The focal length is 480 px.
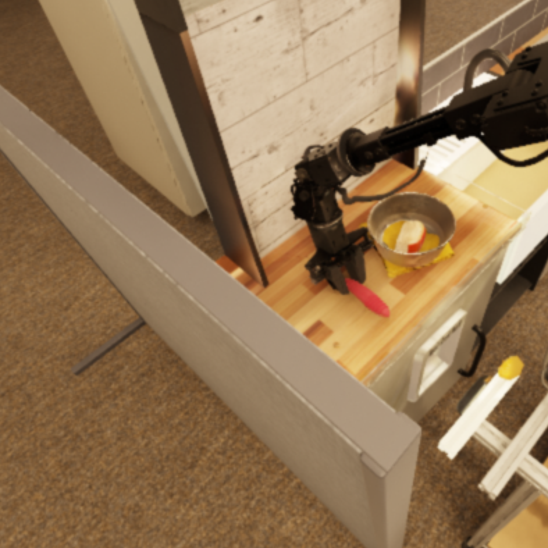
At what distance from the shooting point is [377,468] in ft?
0.934

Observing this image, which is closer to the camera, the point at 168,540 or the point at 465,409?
the point at 465,409

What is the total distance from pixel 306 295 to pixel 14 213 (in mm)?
1371

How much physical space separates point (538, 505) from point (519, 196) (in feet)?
1.768

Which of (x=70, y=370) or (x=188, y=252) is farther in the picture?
(x=70, y=370)

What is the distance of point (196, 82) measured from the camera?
0.456 meters

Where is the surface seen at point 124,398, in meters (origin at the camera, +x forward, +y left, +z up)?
(1.212, 0.349, -0.296)

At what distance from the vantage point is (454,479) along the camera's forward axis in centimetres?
97.0

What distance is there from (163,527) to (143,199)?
1003 millimetres

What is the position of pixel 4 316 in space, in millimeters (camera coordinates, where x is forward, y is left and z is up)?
(1427, 723, -114)

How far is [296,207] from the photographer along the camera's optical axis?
1.906 ft

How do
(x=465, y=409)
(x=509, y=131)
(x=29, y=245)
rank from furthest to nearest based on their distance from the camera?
1. (x=29, y=245)
2. (x=465, y=409)
3. (x=509, y=131)

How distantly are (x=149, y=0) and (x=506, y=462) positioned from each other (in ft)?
1.867

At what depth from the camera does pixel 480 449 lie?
3.261ft

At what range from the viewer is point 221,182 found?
55.9 centimetres

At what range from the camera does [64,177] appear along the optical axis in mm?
493

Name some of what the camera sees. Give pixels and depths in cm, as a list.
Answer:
- silver metal container (415,212): 69.4 cm

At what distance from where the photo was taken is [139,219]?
44.1 centimetres
